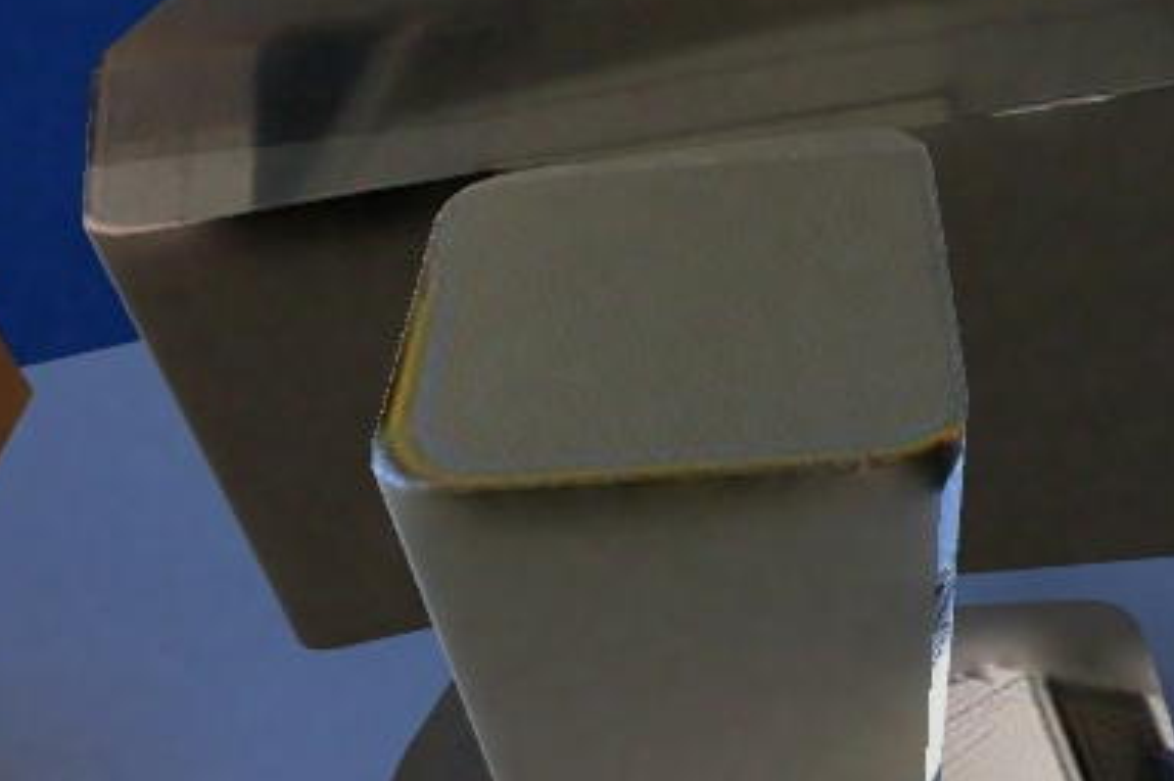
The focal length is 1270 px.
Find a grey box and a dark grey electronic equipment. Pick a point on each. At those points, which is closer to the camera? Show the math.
Grey box: pixel (706, 663), depth ≈ 31.2 cm
Dark grey electronic equipment: pixel (1092, 280), depth ≈ 37.6 cm
Comparison: 31.2 < 37.6
Answer: grey box
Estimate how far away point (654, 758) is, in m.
0.34
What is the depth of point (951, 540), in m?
0.29
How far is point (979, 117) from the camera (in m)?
0.34
